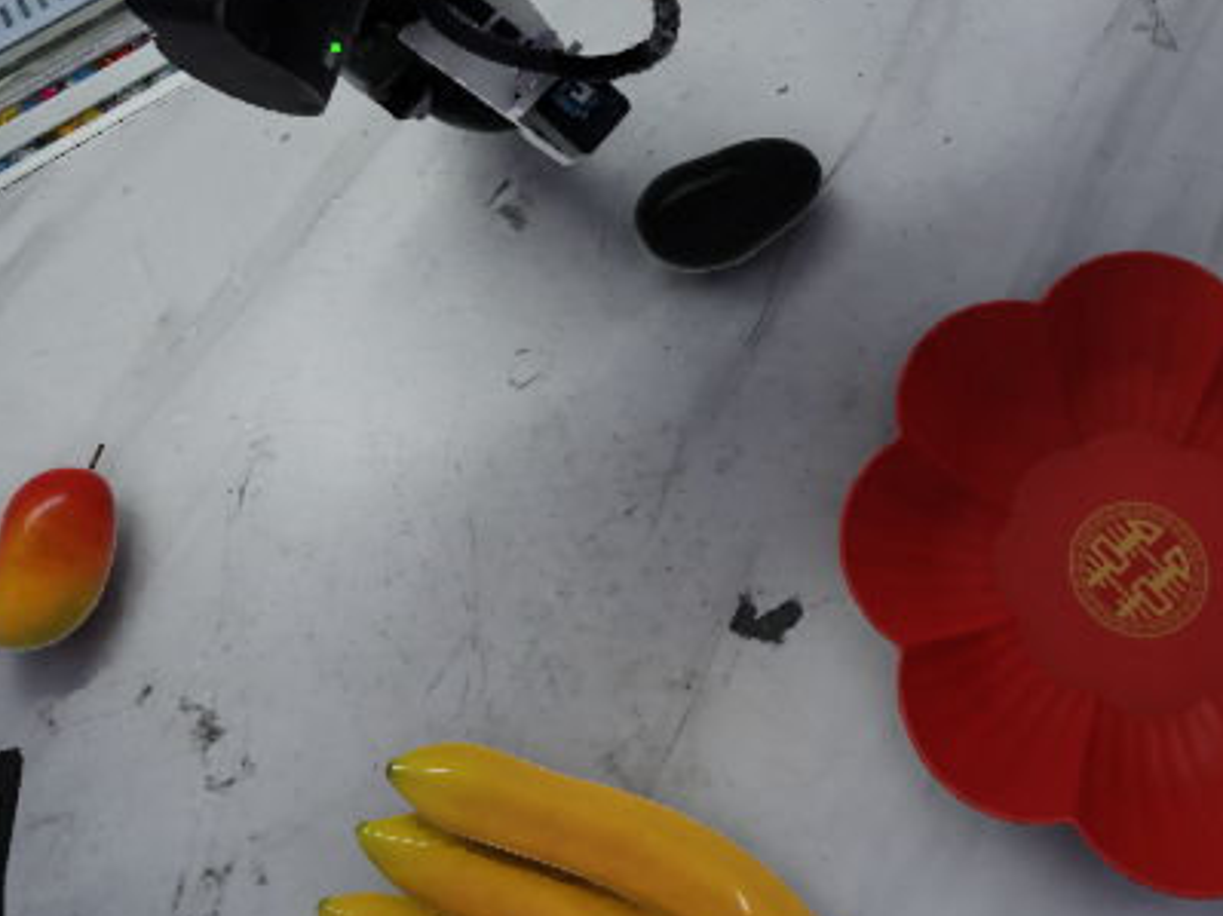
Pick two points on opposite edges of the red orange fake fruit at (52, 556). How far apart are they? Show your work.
True span: about 8.1 cm
Edges: (29, 649), (75, 465)
Span in pixels = sqrt((75 - 29)^2 + (649 - 465)^2) = 190 px
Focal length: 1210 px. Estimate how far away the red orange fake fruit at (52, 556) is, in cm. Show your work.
Distance = focal length * true span / span in pixels = 1210 * 8.1 / 190 = 51.6 cm
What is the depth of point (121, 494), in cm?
58.1
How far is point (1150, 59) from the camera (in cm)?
62.5
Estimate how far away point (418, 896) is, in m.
0.448
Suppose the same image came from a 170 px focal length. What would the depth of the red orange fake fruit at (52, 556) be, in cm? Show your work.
Distance = focal length * true span / span in pixels = 170 * 8.1 / 190 = 7.2 cm
